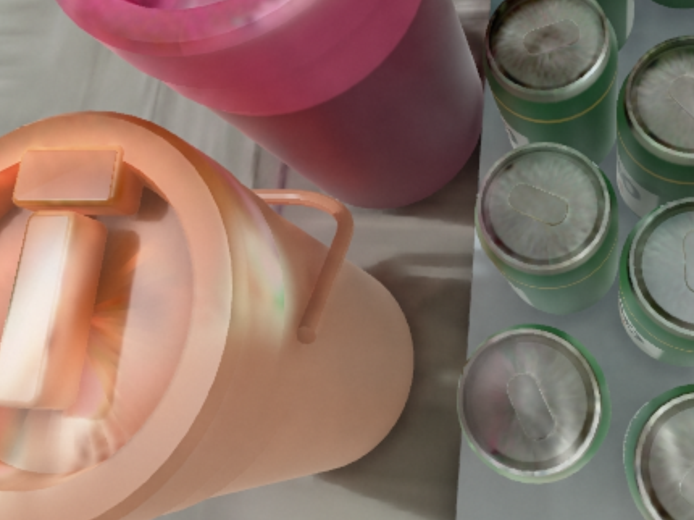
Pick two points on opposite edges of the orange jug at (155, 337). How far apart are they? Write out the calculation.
True size: about 11.5 cm
Edges: (155, 124), (155, 517)
Size in pixels = 517 - 124 = 393 px
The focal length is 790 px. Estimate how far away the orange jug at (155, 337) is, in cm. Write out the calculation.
Distance = focal length * true size / size in pixels = 790 * 11.5 / 393 = 23.1 cm
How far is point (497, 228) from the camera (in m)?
0.31
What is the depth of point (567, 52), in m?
0.33
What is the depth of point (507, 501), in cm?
38.5
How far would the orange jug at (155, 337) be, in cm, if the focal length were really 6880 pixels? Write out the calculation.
Distance = focal length * true size / size in pixels = 6880 * 11.5 / 393 = 201.3 cm
